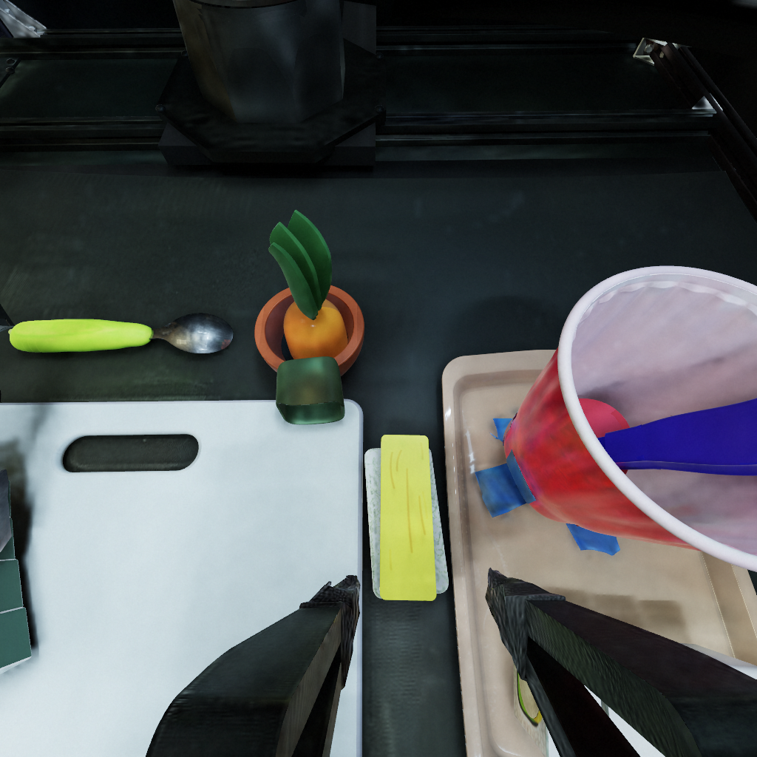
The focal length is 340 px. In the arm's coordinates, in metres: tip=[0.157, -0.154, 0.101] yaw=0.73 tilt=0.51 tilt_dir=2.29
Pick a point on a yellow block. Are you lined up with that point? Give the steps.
Yellow block: pixel (399, 455)
Going straight down, the gripper lands at: (413, 574)
Gap right in the image ≈ -0.006 m
Gap up in the image ≈ 0.054 m
Image right, in the arm's axes = (cos(yaw), sin(yaw)) = (cos(0.73), sin(0.73)) = (0.745, 0.667)
Image up, in the arm's axes = (-sin(yaw), cos(yaw)) = (-0.667, 0.745)
Move = gap right * image right + gap up * image up = -0.006 * (0.745, 0.667) + 0.054 * (-0.667, 0.745) = (-0.040, 0.036) m
New position = tip + move = (0.157, -0.154) + (-0.040, 0.036) = (0.117, -0.118) m
Distance to move = sqrt((-0.040)^2 + 0.036^2) = 0.054 m
Lined up (within 0.02 m)? 0.054 >= 0.02, so no
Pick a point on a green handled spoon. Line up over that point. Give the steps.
Green handled spoon: pixel (117, 333)
Going straight down, the gripper lands at: (413, 574)
Gap right in the image ≈ -0.188 m
Gap up in the image ≈ 0.138 m
Image right, in the arm's axes = (cos(yaw), sin(yaw)) = (cos(0.73), sin(0.73)) = (0.745, 0.667)
Image up, in the arm's axes = (-sin(yaw), cos(yaw)) = (-0.667, 0.745)
Move = gap right * image right + gap up * image up = -0.188 * (0.745, 0.667) + 0.138 * (-0.667, 0.745) = (-0.232, -0.023) m
New position = tip + move = (0.157, -0.154) + (-0.232, -0.023) = (-0.075, -0.177) m
Distance to move = sqrt((-0.232)^2 + (-0.023)^2) = 0.233 m
Lined up before the move (within 0.02 m)? 0.233 >= 0.02, so no
